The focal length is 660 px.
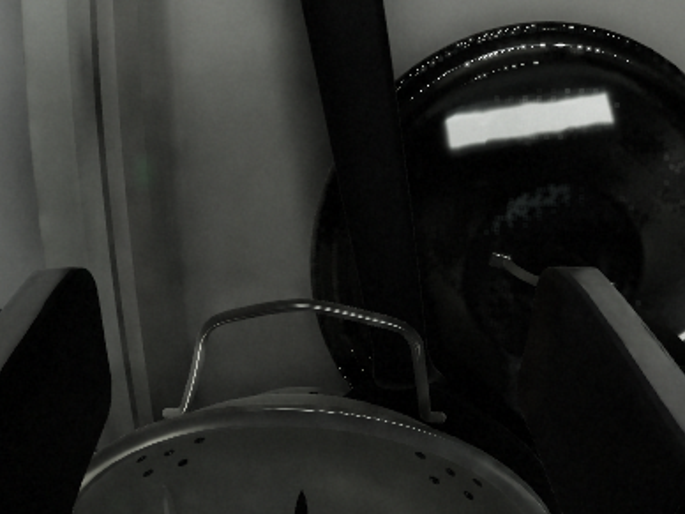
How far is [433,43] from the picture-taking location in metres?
0.12

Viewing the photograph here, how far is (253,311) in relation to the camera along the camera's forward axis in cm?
8.7

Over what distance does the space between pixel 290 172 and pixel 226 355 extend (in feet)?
0.14

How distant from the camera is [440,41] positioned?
0.12 meters

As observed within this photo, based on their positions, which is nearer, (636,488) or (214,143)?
(636,488)

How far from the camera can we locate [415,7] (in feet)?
0.40

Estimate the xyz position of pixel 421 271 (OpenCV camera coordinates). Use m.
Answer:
(0.015, 0.003, 0.129)

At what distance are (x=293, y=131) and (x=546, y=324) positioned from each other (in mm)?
70

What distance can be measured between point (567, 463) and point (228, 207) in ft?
0.29

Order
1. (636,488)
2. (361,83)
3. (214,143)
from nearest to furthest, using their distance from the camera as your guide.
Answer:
(636,488)
(361,83)
(214,143)

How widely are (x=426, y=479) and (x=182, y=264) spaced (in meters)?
0.07

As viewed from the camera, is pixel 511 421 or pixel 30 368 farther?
pixel 511 421

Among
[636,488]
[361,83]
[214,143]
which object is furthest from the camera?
[214,143]

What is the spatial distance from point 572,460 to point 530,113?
0.07 m

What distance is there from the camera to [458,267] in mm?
128

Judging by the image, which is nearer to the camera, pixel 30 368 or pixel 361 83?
pixel 30 368

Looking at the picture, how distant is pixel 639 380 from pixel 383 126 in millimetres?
64

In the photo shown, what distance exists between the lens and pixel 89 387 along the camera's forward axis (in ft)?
0.24

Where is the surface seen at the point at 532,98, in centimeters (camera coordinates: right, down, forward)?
(3.6, -3.0, 11.9)

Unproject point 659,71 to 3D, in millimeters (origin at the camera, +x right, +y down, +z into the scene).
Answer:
(65, -36, 119)

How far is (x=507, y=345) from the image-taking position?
0.13m

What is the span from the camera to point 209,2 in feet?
0.40

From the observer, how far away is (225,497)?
0.468ft
